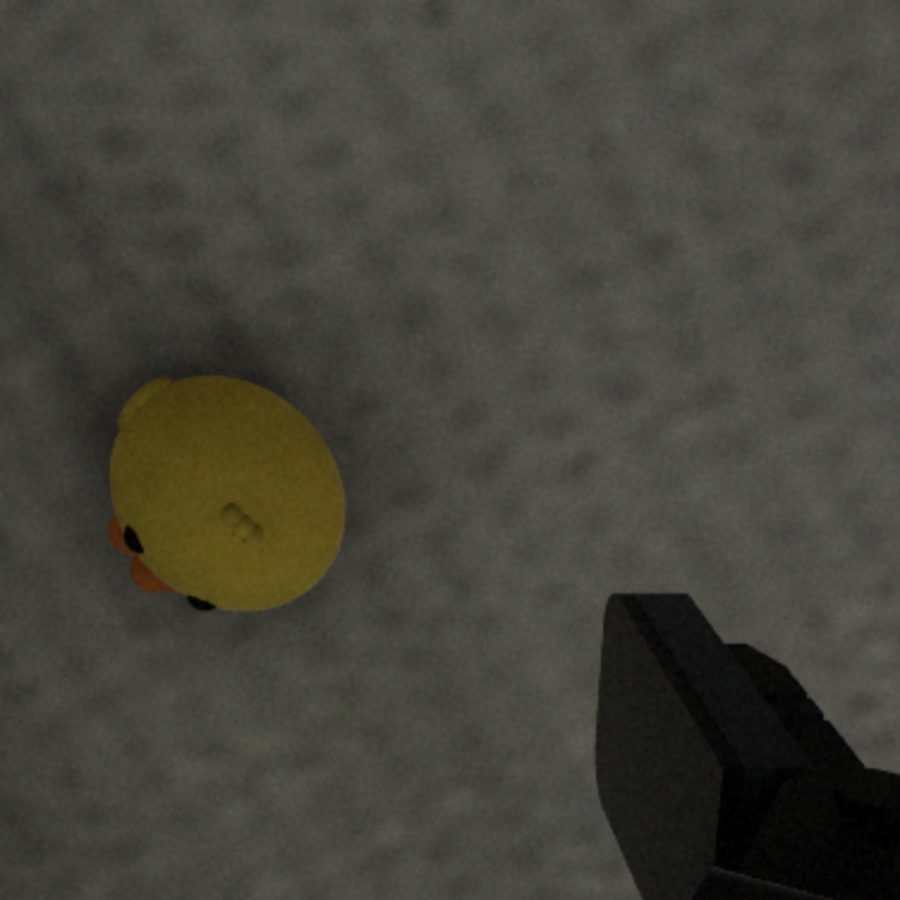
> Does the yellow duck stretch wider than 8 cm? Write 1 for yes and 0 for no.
0
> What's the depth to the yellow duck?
19.8 cm
